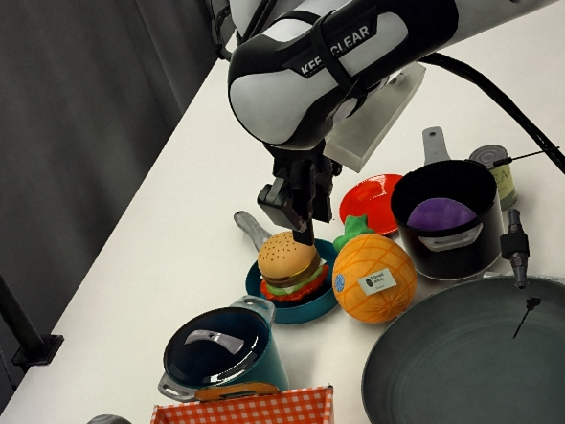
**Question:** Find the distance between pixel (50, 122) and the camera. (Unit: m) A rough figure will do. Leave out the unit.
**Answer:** 2.6

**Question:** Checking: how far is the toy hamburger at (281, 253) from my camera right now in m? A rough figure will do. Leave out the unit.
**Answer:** 1.6

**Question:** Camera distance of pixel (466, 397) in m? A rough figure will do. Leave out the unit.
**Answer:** 1.5

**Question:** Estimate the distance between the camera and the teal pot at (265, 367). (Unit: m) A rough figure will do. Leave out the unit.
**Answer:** 1.5

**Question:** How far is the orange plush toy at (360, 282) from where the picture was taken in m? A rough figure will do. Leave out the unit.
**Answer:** 1.5

